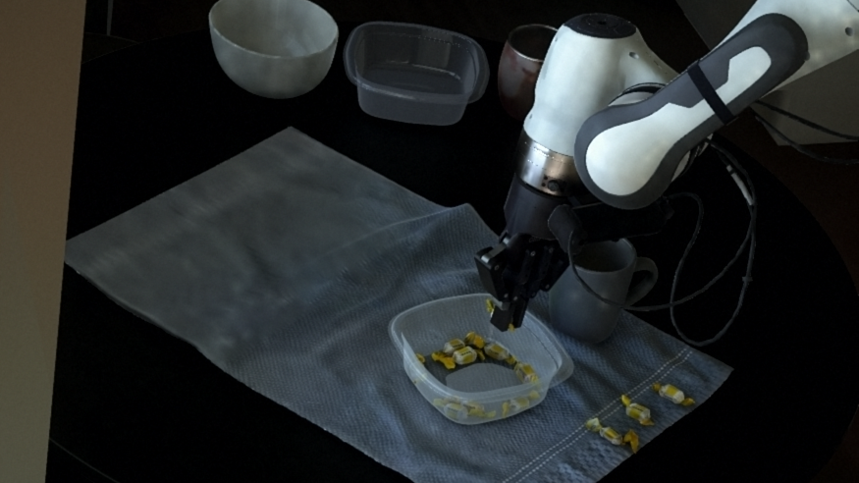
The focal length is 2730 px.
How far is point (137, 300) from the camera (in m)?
2.954
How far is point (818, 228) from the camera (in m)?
3.243
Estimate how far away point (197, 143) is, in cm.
322.9
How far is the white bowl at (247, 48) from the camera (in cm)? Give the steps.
Real span ≈ 15.2 cm
Opposite edges: (210, 32), (333, 56)
Span in the image = sqrt((333 - 210)^2 + (56 - 32)^2) = 125 px
Depth = focal length * real span / span in the image = 2730 * 15.2 / 125 = 332.0 cm
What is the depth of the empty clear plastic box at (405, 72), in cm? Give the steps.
Real span ≈ 17.6 cm
Opposite edges: (343, 62), (486, 85)
Span in the image = sqrt((486 - 343)^2 + (85 - 62)^2) = 145 px
Depth = focal length * real span / span in the image = 2730 * 17.6 / 145 = 331.4 cm
